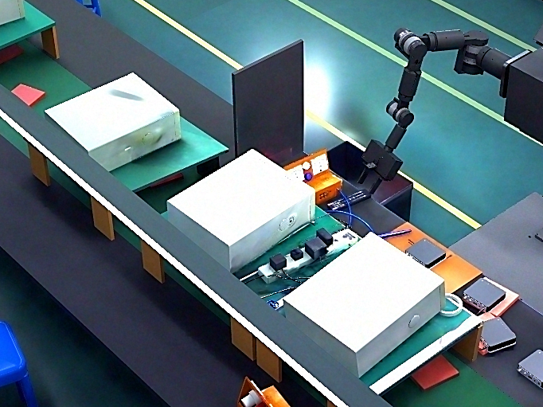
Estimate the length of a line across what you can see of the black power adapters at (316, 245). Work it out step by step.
True span ≈ 10.6 cm
Opposite edges: (308, 254), (329, 233)
Apparent span = √((329 − 308)² + (254 − 233)²) = 30 px
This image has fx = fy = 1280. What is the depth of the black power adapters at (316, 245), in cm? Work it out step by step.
Depth = focal length × true span / apparent span = 1280 × 10.6 / 30 = 452.3 cm
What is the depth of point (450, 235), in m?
5.753
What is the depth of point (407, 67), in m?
4.708
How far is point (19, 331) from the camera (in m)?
5.366
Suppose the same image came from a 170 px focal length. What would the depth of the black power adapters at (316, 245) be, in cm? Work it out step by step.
Depth = focal length × true span / apparent span = 170 × 10.6 / 30 = 60.1 cm
